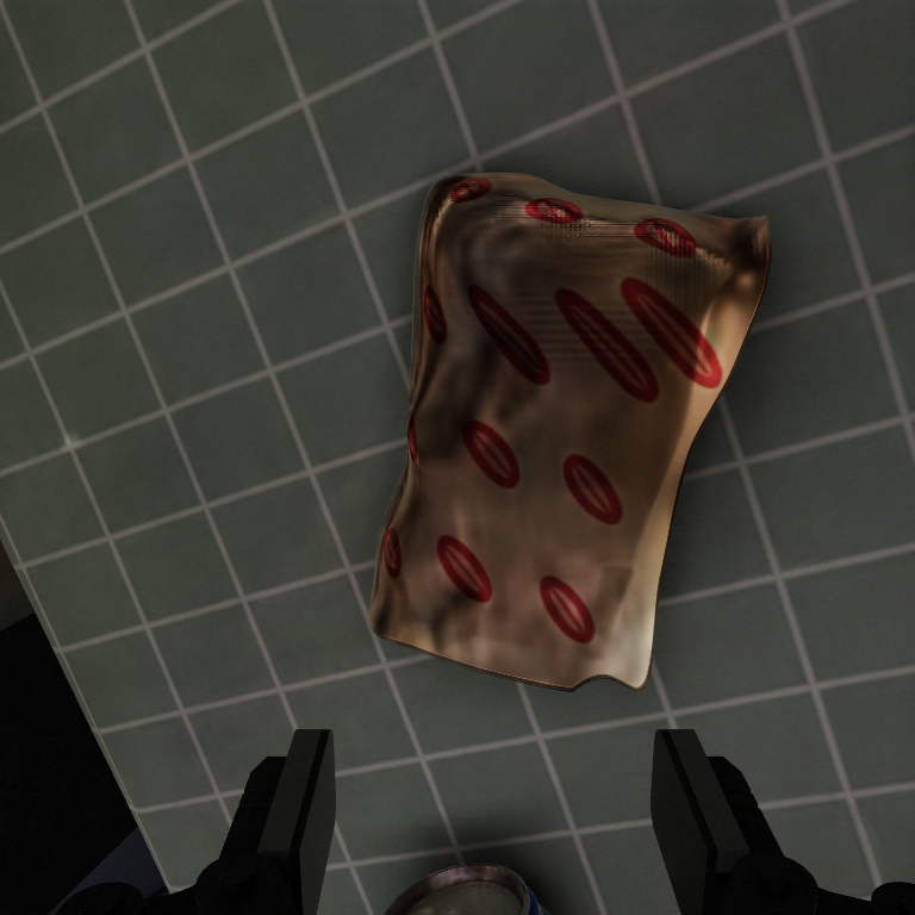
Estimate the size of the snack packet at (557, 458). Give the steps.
Physical size ≈ 14.5 cm
Edges: (518, 681), (603, 197)
Size in pixels = √((603 − 518)² + (681 − 197)²) = 491 px
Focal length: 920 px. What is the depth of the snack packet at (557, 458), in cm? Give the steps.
Depth = focal length × physical size / size in pixels = 920 × 14.5 / 491 = 27.2 cm
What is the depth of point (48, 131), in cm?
33.2
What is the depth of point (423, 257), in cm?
27.3
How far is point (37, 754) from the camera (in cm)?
49.4
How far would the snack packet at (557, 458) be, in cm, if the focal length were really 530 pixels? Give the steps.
Depth = focal length × physical size / size in pixels = 530 × 14.5 / 491 = 15.7 cm
